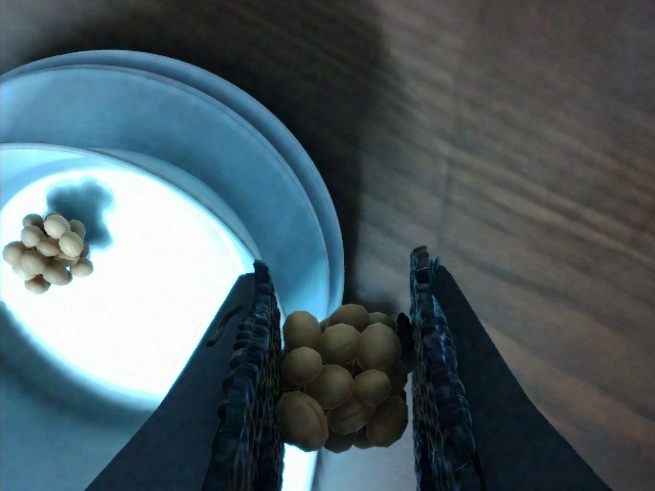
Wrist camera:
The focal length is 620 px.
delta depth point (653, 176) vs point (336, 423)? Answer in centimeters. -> 13.9 cm
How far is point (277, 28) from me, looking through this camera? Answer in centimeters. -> 21.3 cm
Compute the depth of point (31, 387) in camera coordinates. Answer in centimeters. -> 21.1 cm
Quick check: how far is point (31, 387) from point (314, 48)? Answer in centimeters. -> 15.0 cm
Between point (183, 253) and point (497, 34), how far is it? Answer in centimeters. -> 12.9 cm
